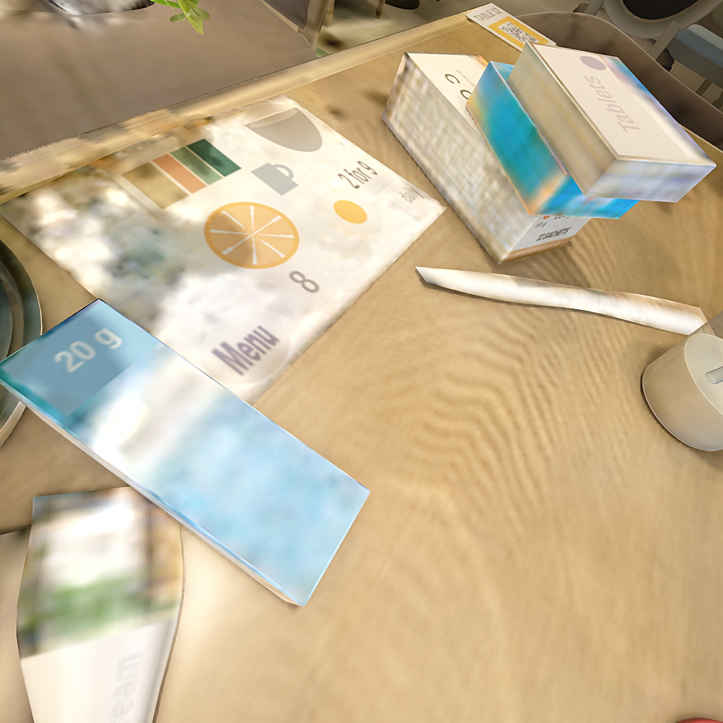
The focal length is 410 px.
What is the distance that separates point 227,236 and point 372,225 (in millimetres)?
91

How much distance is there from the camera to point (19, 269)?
15.8cm

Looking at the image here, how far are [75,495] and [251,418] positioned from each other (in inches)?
2.62

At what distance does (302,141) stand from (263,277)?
0.130 metres

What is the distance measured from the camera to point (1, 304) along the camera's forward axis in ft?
0.496

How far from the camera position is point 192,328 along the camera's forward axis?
18.6 centimetres

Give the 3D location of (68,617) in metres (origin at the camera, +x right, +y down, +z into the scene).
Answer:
(-0.086, 0.075, 0.120)

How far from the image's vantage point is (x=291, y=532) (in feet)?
0.387

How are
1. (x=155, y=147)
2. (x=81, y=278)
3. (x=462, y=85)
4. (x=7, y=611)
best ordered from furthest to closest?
(x=462, y=85), (x=155, y=147), (x=81, y=278), (x=7, y=611)

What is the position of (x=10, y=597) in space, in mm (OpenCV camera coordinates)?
(-103, 69, 119)

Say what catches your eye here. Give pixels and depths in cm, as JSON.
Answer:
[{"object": "flat box", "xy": [586, 135], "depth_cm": 19.6}, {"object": "white paper menu", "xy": [253, 216], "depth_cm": 23.3}, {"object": "green potted plant", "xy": [191, 5], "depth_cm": 20.3}, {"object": "white strip", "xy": [601, 300], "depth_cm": 28.5}]

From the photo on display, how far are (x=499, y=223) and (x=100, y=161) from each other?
0.779 ft

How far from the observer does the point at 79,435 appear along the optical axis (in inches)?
4.53

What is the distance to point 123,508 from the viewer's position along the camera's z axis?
0.141 metres

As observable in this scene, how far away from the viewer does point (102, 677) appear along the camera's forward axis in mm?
115

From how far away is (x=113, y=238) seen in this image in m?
0.198

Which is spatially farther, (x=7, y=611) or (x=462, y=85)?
(x=462, y=85)

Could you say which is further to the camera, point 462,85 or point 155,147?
point 462,85
